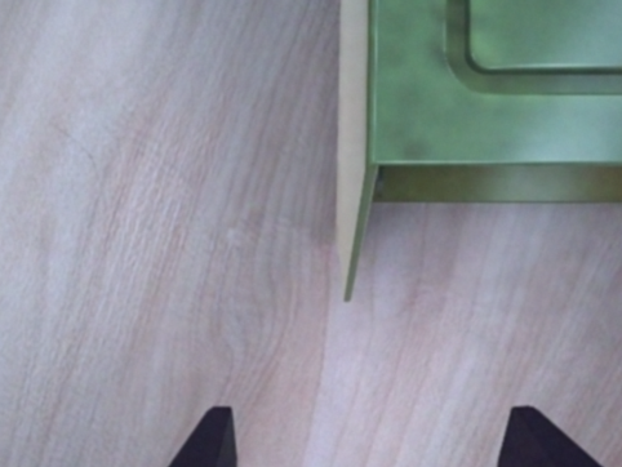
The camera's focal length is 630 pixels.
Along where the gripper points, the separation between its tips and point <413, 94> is 3cm.
